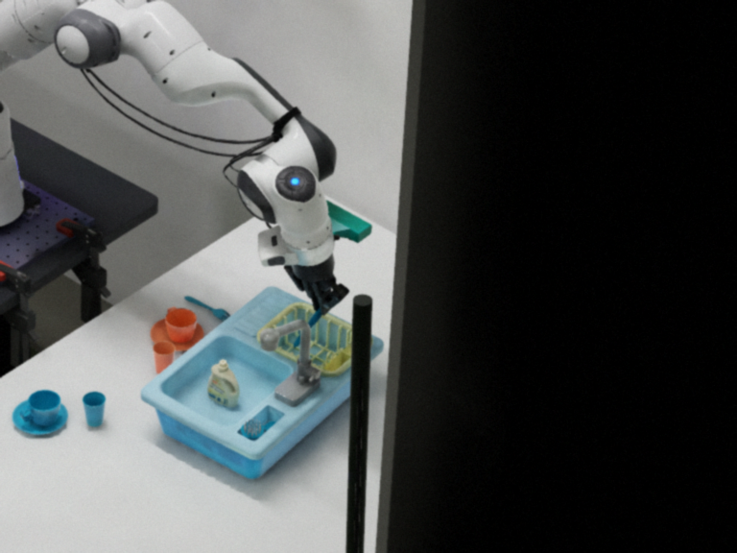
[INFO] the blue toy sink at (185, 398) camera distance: 433 centimeters
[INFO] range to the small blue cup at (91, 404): 432 centimeters
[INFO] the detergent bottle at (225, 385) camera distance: 429 centimeters
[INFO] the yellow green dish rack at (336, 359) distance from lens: 434 centimeters
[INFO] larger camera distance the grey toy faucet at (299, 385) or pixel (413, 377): the grey toy faucet at (299, 385)
